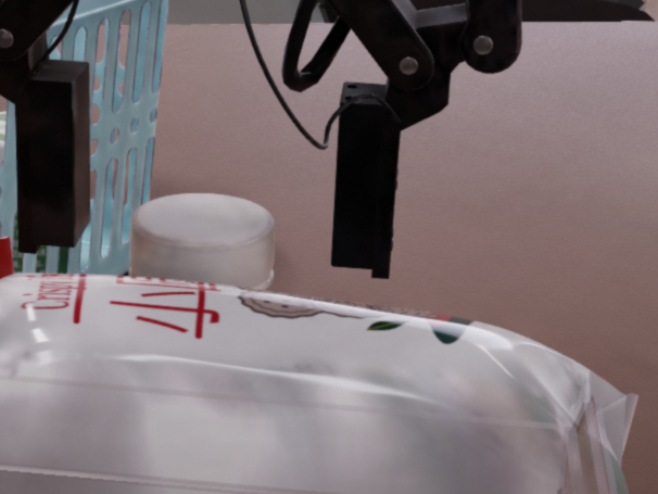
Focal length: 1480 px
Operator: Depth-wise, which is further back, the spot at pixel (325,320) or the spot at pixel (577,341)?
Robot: The spot at pixel (577,341)
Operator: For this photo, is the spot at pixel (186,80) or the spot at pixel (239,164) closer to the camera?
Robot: The spot at pixel (239,164)
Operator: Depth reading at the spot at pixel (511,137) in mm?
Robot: 1028 millimetres
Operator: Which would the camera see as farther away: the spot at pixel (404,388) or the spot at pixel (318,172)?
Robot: The spot at pixel (318,172)
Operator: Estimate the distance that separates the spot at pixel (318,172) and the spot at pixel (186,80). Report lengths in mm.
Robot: 213 millimetres
